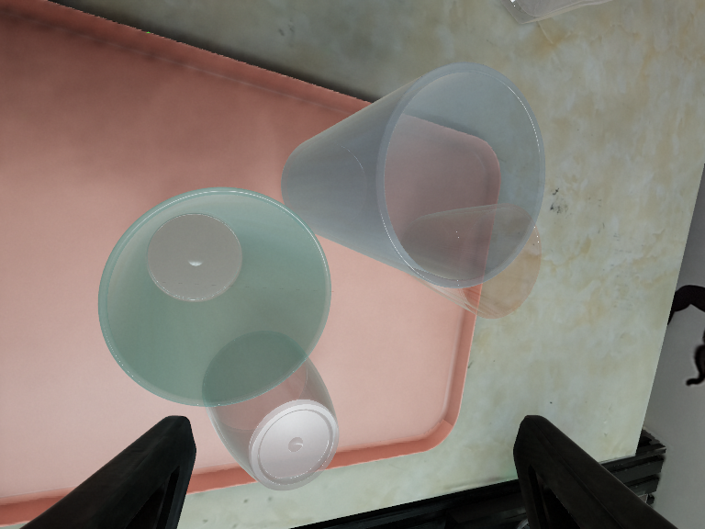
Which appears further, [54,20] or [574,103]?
[574,103]

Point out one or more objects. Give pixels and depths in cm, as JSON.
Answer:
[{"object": "teal glass", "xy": [216, 289], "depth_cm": 24.4}, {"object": "blue glass", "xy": [414, 205], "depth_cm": 23.7}]

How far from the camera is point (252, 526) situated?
293 millimetres

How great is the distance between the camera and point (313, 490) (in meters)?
0.312

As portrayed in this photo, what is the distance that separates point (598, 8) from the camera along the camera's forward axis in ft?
1.225

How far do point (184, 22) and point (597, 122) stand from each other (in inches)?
15.03

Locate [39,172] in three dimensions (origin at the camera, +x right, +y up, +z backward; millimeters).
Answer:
(-159, 47, -202)

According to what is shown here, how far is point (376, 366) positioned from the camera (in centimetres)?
31.7

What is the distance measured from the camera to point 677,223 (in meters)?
0.496

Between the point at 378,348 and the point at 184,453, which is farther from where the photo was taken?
the point at 378,348

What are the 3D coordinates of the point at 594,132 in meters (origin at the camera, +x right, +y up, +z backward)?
(0.243, 0.132, -0.398)

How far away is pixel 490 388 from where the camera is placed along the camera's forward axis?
0.387m

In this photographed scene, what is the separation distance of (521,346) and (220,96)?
348 mm

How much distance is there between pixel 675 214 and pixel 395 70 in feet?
1.400

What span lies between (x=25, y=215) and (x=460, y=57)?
30.6 centimetres

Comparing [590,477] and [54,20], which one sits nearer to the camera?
[590,477]

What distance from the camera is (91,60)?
0.204 meters

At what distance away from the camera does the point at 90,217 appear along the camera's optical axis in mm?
215
